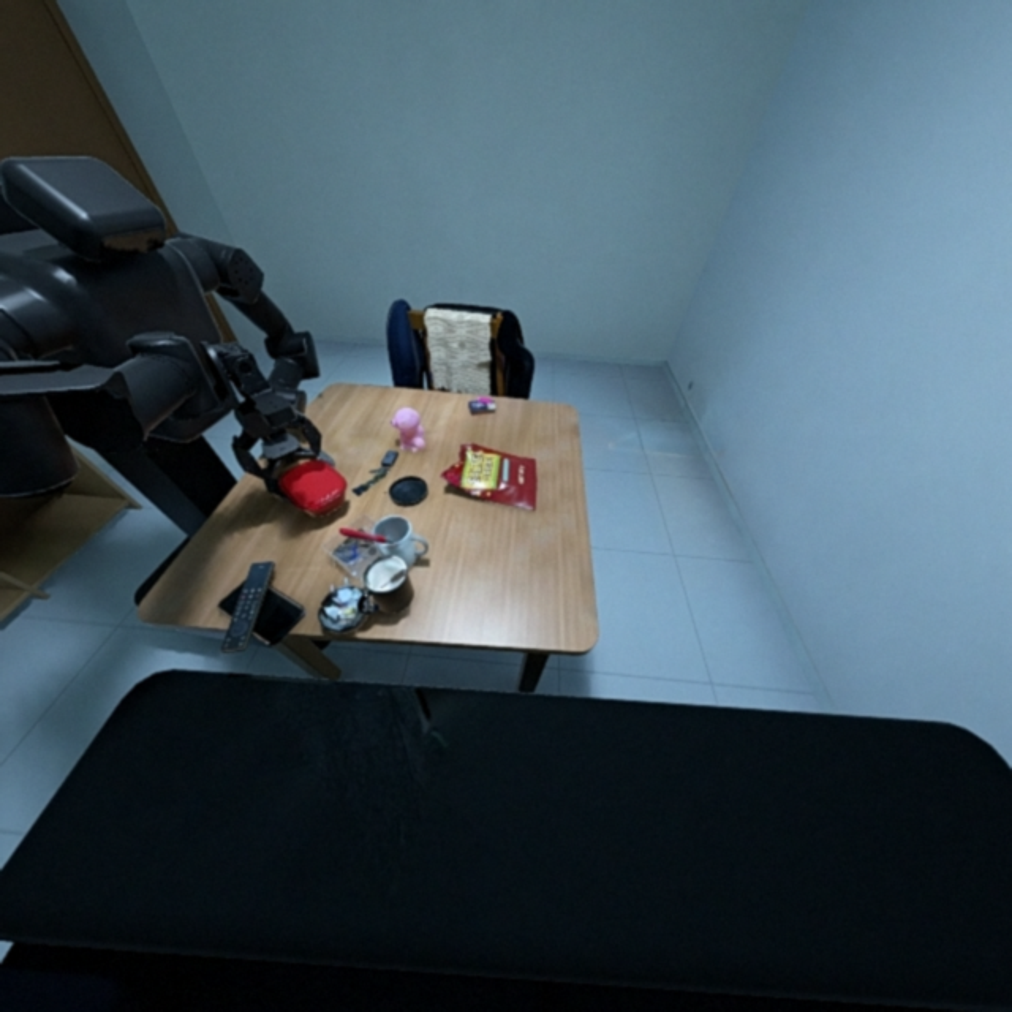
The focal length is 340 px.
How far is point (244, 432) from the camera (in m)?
0.678
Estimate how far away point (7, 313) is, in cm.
49.0
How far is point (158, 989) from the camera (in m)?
0.536
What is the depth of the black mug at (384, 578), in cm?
66.2
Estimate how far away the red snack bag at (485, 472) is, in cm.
90.5
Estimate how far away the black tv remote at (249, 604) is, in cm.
62.8
